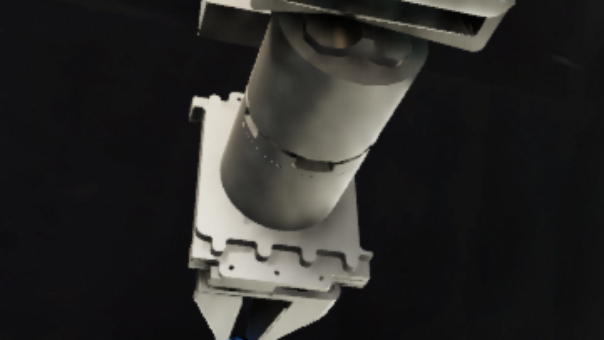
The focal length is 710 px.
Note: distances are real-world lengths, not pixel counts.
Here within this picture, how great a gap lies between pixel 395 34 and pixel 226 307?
153 millimetres

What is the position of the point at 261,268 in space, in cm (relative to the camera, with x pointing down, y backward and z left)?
(4.2, -31.1, 1.7)

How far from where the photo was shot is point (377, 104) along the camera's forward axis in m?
0.248

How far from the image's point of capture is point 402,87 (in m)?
0.248

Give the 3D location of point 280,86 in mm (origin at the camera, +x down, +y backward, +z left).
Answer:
(-30, -252, 8)

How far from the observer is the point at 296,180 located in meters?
0.284

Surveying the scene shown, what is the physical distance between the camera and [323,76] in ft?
0.773

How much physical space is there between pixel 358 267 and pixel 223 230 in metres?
0.064

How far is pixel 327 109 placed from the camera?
24.8cm

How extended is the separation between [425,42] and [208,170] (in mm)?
119

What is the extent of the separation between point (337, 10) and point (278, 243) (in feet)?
0.409

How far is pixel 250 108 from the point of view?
0.907 feet

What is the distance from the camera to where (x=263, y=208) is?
30.6 centimetres

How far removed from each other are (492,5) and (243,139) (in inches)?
4.66

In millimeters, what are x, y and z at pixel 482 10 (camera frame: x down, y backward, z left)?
(-48, -214, -54)

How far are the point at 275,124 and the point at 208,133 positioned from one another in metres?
0.077

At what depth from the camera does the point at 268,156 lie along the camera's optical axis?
28.0 cm

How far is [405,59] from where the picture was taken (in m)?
0.247
